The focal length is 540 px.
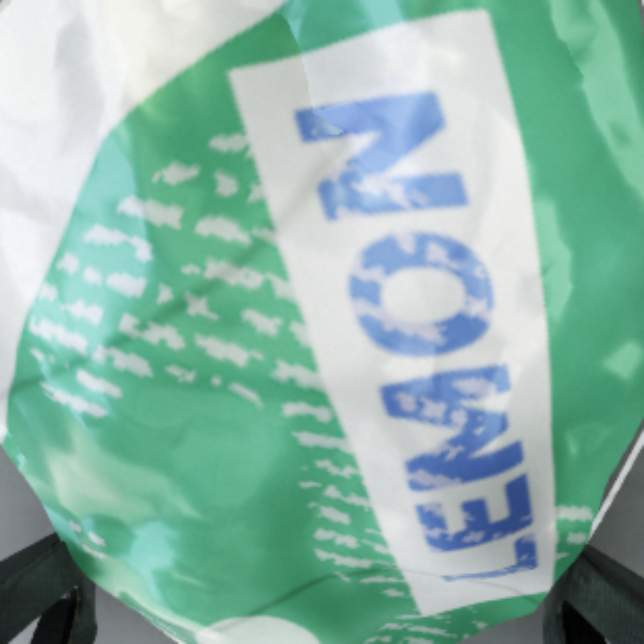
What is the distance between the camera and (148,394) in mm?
62

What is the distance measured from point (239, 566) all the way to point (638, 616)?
60 mm

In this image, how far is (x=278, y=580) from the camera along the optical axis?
3.08 inches

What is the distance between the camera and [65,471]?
0.241ft

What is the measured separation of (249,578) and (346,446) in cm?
3.0

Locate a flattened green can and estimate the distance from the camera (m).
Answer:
(228, 346), 0.061 m

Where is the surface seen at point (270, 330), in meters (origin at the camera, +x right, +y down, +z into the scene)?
(-0.006, 0.001, 0.060)

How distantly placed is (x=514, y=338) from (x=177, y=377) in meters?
0.040

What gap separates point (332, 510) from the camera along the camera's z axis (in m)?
0.073

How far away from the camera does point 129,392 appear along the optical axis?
0.062 m

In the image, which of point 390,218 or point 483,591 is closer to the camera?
point 390,218

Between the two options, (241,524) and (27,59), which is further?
(241,524)

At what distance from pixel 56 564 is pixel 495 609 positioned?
82 millimetres

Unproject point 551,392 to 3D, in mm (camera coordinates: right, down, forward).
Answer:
(30, 9, 66)

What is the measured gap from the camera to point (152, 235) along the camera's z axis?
2.20 inches

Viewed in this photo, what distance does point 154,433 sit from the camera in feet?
0.213

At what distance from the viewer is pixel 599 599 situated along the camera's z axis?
7.1 centimetres
